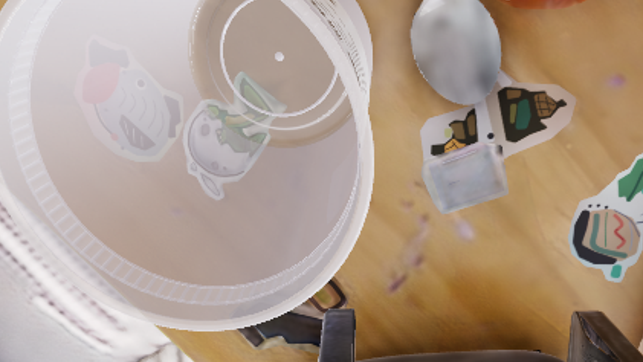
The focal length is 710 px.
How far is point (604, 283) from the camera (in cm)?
34.6
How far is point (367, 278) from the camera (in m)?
0.37
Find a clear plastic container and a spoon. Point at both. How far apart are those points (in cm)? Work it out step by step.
Clear plastic container: at (159, 60), depth ≈ 30.1 cm
Spoon: at (468, 72), depth ≈ 30.2 cm
Difference across the image ≈ 13.1 cm
Depth difference = 30.2 - 30.1 = 0.1 cm
Straight-line distance = √(difference across the image² + depth difference²) = √(13.1² + 0.1²) = 13.1 cm
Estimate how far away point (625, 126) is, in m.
0.31
